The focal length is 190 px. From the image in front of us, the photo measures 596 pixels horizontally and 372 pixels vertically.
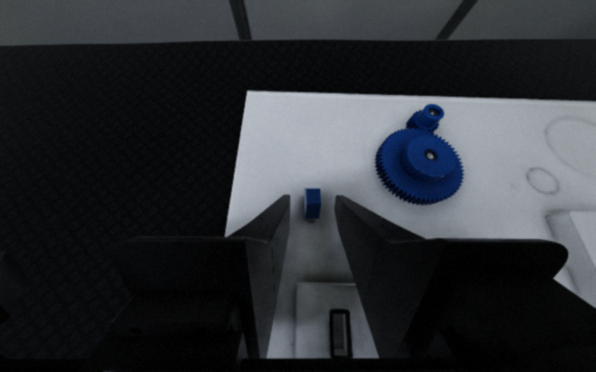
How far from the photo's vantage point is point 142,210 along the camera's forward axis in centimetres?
14.2

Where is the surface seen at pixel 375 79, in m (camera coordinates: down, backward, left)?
(-0.110, -0.193, -0.080)

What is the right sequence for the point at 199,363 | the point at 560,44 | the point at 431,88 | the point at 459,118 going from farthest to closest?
the point at 560,44 > the point at 431,88 > the point at 459,118 > the point at 199,363

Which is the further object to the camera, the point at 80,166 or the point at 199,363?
the point at 80,166

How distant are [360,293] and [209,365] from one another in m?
0.063

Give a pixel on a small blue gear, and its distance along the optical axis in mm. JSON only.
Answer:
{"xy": [418, 117], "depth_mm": 152}

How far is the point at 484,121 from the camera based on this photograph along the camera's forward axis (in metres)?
0.168

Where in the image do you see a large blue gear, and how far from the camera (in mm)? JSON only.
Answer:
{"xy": [398, 155], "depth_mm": 143}

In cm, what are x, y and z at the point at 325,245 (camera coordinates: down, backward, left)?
(4.1, -12.9, -1.9)

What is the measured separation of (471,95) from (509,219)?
0.127 m

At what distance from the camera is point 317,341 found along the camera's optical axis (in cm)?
10.3

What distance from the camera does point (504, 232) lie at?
0.134 m

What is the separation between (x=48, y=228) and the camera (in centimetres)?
13.7

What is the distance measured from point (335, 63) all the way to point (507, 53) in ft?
0.638

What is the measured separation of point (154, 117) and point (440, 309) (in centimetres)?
22.9

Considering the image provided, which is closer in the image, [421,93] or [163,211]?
[163,211]

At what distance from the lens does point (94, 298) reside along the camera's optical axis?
0.400 feet

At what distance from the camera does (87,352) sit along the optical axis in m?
0.112

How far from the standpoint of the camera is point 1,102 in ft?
0.576
